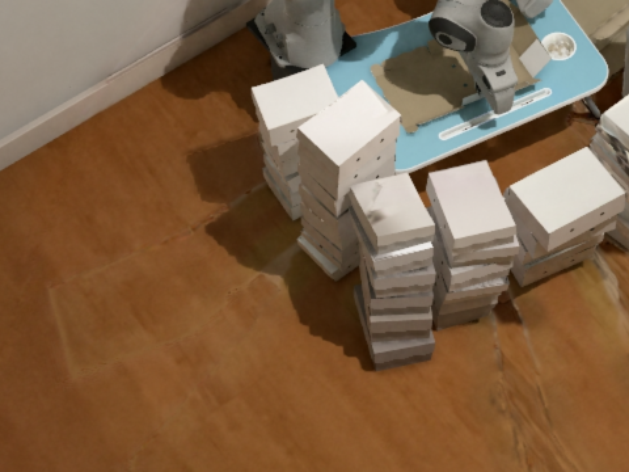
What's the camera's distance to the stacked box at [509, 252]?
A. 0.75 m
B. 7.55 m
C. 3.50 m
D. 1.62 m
C

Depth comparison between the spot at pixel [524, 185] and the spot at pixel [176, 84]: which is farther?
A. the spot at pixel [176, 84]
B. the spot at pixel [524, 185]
A

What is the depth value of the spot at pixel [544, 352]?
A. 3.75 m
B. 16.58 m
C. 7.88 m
A

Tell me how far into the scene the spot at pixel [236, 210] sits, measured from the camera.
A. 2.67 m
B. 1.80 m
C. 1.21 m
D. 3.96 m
D

